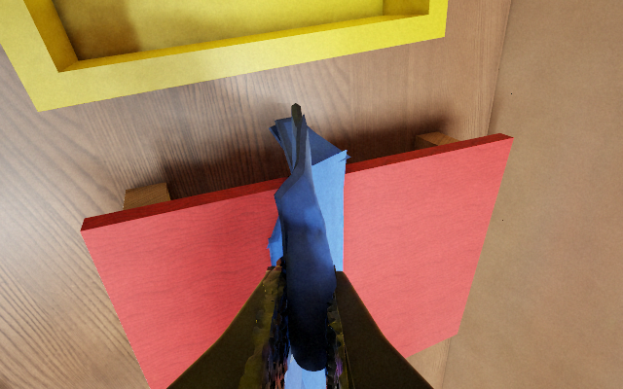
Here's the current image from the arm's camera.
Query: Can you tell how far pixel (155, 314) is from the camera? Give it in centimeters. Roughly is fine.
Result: 30 centimeters.
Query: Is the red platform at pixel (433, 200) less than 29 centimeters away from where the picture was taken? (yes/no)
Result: No.
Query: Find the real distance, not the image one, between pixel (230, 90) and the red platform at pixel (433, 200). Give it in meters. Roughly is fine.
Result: 0.26 meters.
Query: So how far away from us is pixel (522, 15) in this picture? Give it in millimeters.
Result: 432 millimeters.
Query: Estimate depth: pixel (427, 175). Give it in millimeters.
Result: 366 millimeters.
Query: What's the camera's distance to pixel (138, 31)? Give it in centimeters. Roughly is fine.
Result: 29 centimeters.
